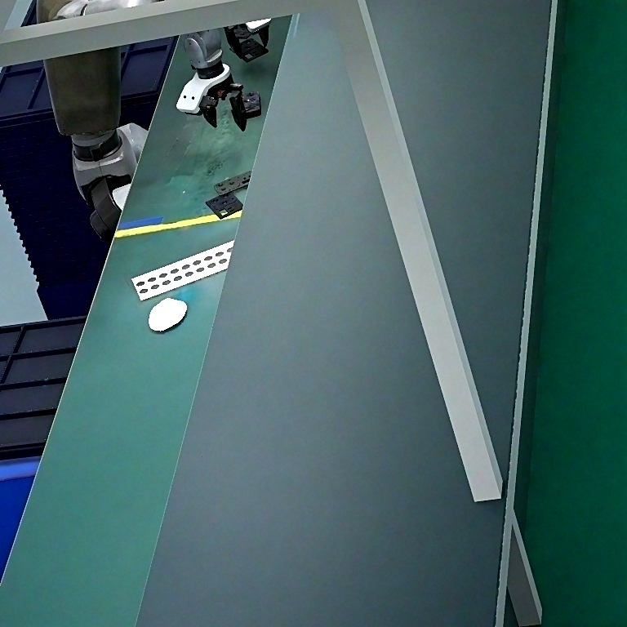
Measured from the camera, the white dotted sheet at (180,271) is 437 centimetres away.
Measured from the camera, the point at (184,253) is 442 centimetres away.
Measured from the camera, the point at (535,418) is 377 centimetres away.
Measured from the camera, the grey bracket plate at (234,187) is 454 centimetres away.
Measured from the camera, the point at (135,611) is 364 centimetres away.
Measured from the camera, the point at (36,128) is 512 centimetres away.
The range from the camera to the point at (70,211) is 523 centimetres.
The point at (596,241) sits 411 centimetres from the camera.
